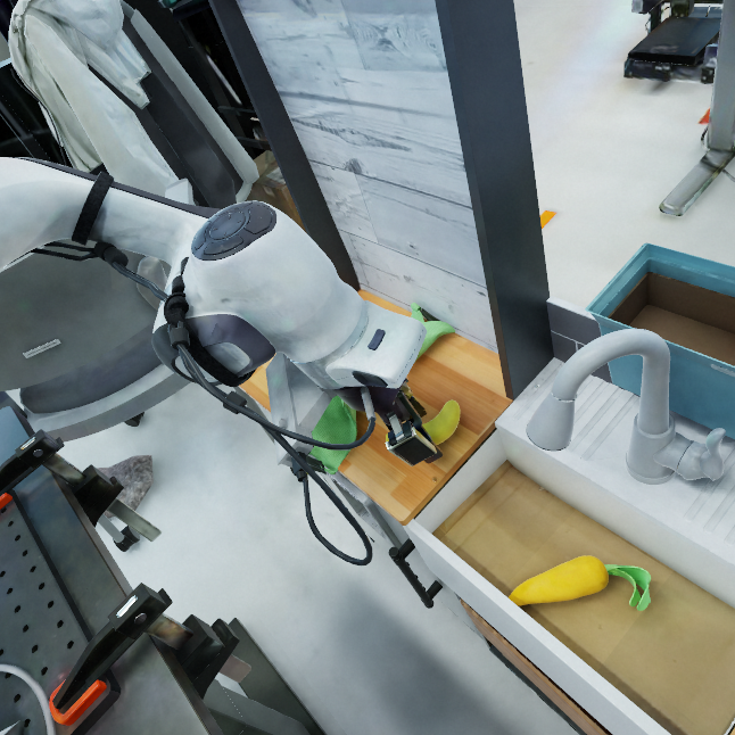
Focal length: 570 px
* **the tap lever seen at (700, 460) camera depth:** 51 centimeters
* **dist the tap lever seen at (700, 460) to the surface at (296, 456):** 36 centimeters
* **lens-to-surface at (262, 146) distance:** 212 centimeters
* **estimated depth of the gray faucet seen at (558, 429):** 47 centimeters
